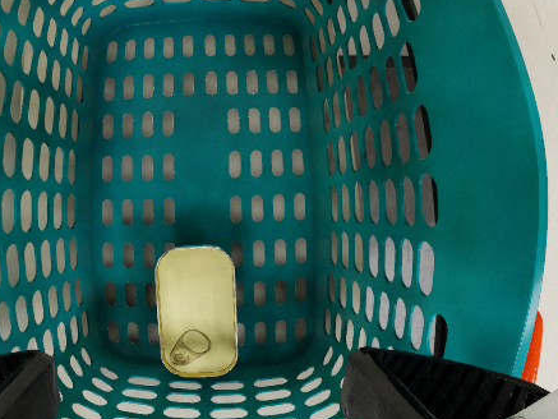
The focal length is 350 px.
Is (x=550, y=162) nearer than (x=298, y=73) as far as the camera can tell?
Yes

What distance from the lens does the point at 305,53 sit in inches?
11.38

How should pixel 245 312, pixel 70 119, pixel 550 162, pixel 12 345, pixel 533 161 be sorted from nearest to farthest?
1. pixel 533 161
2. pixel 12 345
3. pixel 550 162
4. pixel 70 119
5. pixel 245 312

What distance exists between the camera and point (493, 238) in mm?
123

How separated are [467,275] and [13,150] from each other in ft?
1.148

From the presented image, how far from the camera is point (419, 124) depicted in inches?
43.59

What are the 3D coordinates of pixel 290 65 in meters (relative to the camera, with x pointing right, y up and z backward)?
(0.013, 0.128, -0.296)

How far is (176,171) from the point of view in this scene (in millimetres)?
279

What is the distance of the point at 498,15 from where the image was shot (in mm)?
99

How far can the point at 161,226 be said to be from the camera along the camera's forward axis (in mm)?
277

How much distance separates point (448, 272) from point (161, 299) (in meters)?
0.185

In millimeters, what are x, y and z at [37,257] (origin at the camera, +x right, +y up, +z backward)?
(-154, -38, -187)

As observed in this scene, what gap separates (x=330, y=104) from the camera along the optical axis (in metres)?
0.258

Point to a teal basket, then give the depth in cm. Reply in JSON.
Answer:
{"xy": [488, 187], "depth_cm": 12.4}

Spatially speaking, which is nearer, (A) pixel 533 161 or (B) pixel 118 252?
(A) pixel 533 161

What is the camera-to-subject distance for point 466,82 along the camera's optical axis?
12.7cm

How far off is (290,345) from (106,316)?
16.2cm

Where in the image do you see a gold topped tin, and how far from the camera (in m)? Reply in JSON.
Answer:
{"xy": [206, 279], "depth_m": 0.238}

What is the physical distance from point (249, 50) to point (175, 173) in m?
0.131
